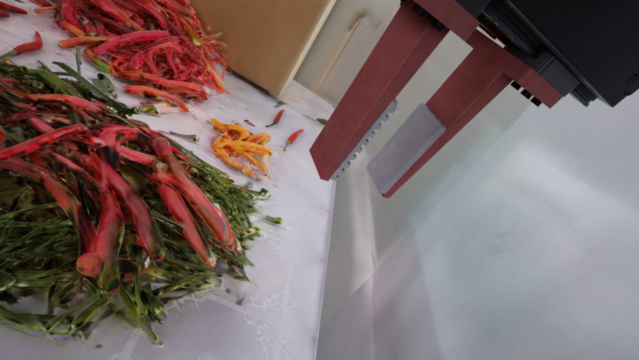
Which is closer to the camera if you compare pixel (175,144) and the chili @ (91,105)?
the chili @ (91,105)
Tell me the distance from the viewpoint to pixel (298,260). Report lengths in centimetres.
31.8 cm
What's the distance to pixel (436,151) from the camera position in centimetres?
15.0 cm
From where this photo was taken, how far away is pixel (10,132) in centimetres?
21.2 cm
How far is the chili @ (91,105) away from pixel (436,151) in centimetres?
23.9 cm
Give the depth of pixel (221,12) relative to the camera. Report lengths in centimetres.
54.2 cm
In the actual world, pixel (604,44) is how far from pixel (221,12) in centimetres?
53.6 cm
